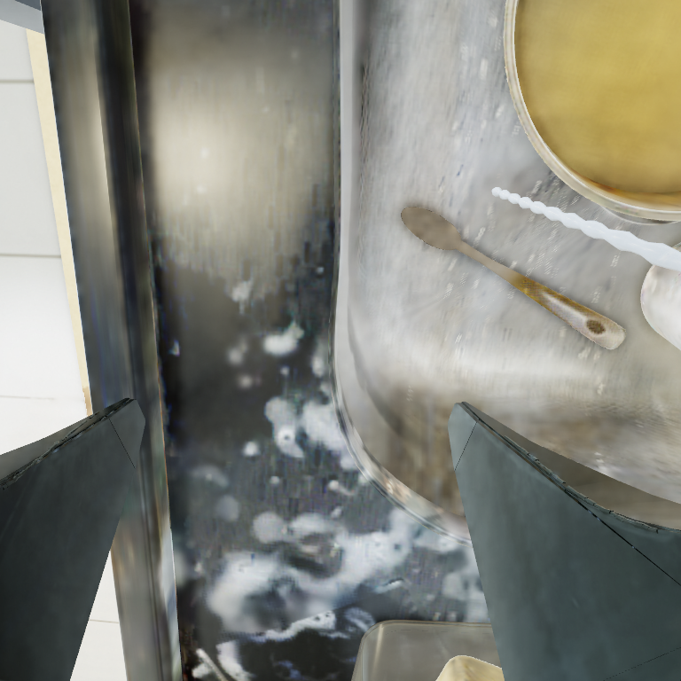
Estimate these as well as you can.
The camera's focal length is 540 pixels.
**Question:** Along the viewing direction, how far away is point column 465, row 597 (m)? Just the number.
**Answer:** 0.276

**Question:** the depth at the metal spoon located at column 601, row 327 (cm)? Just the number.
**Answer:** 40.1

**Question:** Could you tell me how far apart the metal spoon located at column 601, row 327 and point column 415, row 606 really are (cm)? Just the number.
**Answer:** 24.2

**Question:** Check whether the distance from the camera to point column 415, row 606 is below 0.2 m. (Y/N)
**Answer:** N

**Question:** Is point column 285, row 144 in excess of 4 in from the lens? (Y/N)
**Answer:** Y

